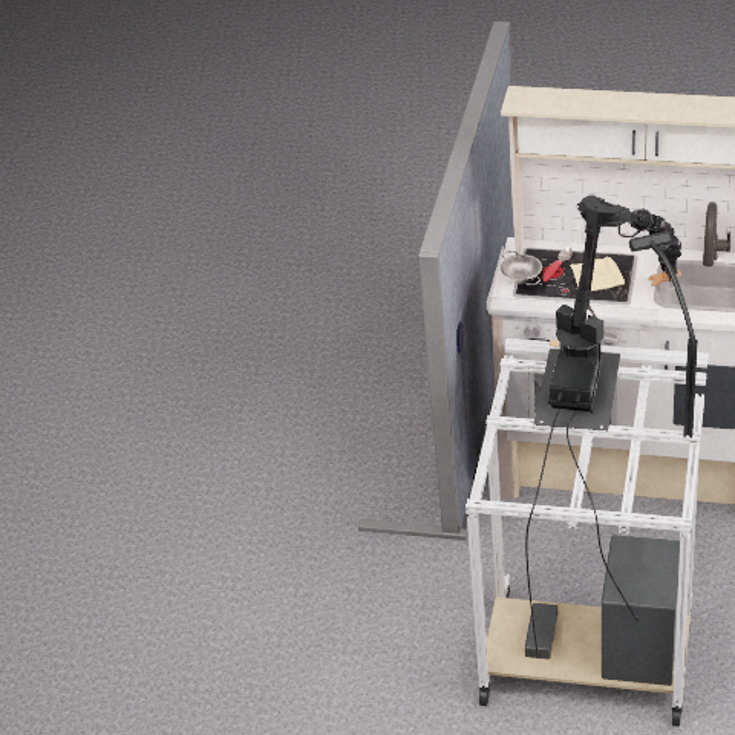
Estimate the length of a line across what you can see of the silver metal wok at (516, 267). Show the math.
Real size ≈ 9.9 cm
Endpoints: (500, 265), (541, 271)
Size in the image = √((541 - 500)² + (271 - 265)²) = 41 px
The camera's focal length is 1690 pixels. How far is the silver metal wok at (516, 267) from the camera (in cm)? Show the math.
Distance from the camera = focal length × real size / size in the image = 1690 × 9.9 / 41 = 408.1 cm
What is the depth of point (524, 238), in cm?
415.9
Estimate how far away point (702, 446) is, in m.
4.15
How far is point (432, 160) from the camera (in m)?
5.59
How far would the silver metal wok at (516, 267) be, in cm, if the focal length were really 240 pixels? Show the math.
Distance from the camera = focal length × real size / size in the image = 240 × 9.9 / 41 = 58.0 cm
